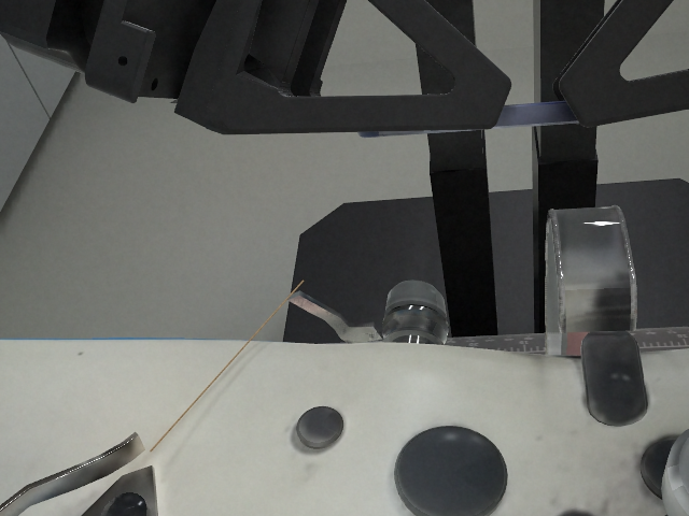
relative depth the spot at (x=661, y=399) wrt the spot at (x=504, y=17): -178 cm
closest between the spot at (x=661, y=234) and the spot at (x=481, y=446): the spot at (x=481, y=446)
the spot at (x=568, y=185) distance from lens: 72 cm
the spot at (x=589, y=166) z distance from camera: 70 cm
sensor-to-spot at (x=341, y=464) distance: 13 cm
